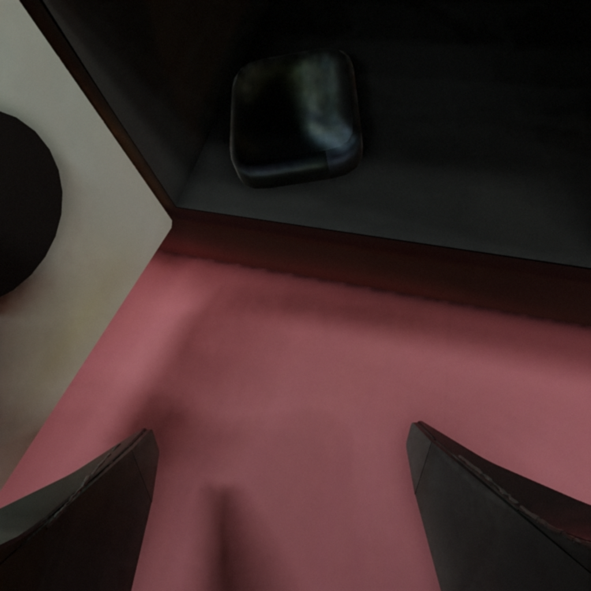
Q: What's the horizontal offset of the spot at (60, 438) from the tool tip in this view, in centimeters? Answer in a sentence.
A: Relative to the jaws, the side-to-side position of the spot at (60, 438) is 8.1 cm left.
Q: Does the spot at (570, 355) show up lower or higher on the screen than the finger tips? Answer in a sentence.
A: The spot at (570, 355) is higher in the image.
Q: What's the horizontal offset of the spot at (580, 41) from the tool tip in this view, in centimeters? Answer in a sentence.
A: Relative to the jaws, the side-to-side position of the spot at (580, 41) is 10.5 cm right.
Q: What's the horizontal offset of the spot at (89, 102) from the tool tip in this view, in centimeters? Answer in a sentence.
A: Relative to the jaws, the side-to-side position of the spot at (89, 102) is 4.8 cm left.
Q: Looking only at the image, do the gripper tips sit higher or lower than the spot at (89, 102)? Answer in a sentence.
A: In the image, the gripper tips appear lower than the spot at (89, 102).
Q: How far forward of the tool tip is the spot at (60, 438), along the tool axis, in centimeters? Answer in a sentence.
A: Ignoring sideways offset, the spot at (60, 438) is ahead of the fingertips along the gripper's axis by 2.9 cm.
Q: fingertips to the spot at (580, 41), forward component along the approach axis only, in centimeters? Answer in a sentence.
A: Measured along the approach axis, the fingertips are short of the spot at (580, 41) by 11.1 cm.
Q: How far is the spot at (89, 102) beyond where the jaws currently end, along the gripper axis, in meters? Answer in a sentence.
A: The approach-axis offset between the TCP and the spot at (89, 102) is 0.053 m.
